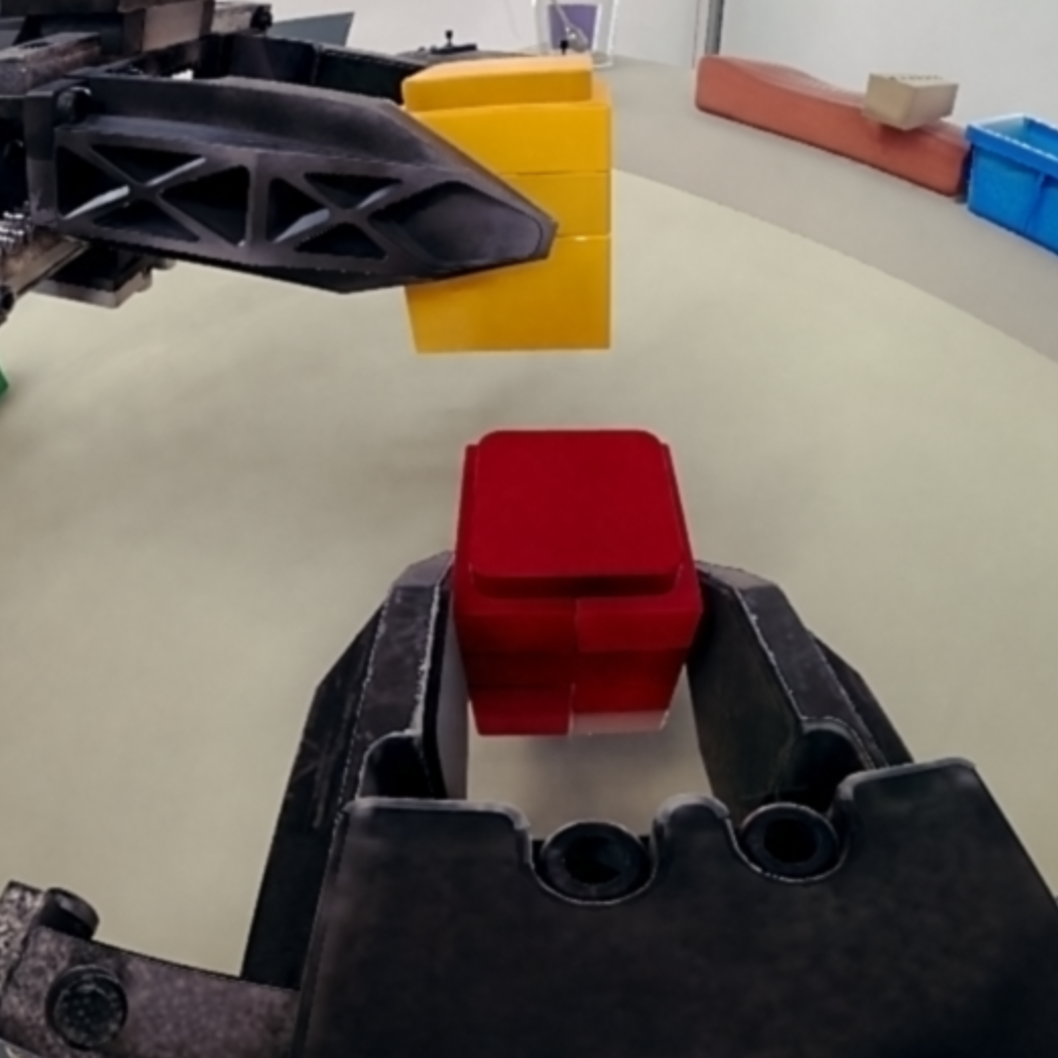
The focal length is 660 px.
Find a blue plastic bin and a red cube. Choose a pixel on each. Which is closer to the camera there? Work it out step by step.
Blue plastic bin: pixel (1054, 167), depth ≈ 28.7 cm
Red cube: pixel (587, 622), depth ≈ 8.1 cm
Comparison: 8.1 < 28.7
Answer: red cube
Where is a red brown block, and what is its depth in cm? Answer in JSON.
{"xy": [839, 122], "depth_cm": 40.0}
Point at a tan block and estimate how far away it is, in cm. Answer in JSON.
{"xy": [902, 94], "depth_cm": 33.0}
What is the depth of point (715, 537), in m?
0.161
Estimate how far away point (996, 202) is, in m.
0.338
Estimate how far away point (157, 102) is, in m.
0.066
